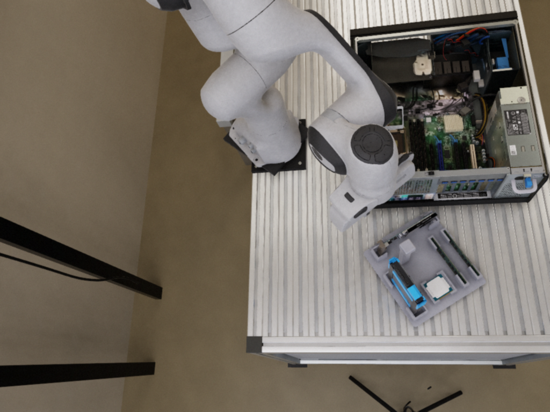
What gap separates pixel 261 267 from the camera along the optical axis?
1278 millimetres

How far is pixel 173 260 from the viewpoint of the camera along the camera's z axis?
2.232 metres

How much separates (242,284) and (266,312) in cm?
90.4

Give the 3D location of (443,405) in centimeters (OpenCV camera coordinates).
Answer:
(64.1, 75.9, 180.4)

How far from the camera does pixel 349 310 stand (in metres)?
1.194

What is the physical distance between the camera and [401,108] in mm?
1289

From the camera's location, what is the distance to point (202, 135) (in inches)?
96.25

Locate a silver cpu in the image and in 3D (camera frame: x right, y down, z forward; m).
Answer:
(436, 291), at (0.392, 0.208, 1.152)

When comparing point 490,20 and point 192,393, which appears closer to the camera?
point 490,20

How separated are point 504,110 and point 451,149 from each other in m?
0.177

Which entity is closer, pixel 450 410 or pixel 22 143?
pixel 22 143

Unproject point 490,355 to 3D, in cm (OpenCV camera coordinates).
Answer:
(66.6, 46.2, 146.5)

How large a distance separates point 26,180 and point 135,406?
1.081m

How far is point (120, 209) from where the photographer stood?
2.129m

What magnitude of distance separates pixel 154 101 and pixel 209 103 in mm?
1642

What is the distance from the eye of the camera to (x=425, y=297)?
1164mm

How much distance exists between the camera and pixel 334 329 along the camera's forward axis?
1.185m

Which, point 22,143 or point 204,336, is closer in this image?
point 22,143

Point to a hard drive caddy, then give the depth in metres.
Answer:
(401, 278), 1.037 metres
